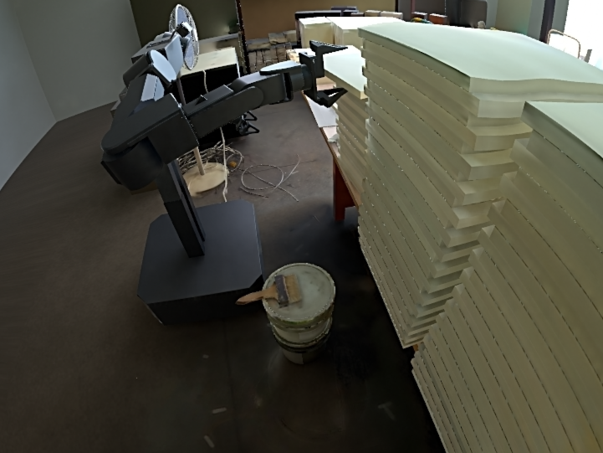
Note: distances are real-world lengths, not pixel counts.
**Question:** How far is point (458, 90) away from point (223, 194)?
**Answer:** 204 cm

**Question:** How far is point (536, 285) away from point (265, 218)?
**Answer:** 182 cm

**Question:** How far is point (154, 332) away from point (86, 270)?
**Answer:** 77 cm

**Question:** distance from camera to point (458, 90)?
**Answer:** 25 cm

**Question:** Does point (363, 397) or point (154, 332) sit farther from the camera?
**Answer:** point (154, 332)

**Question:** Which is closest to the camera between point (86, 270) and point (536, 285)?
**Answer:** point (536, 285)

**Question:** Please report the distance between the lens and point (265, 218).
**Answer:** 197 cm

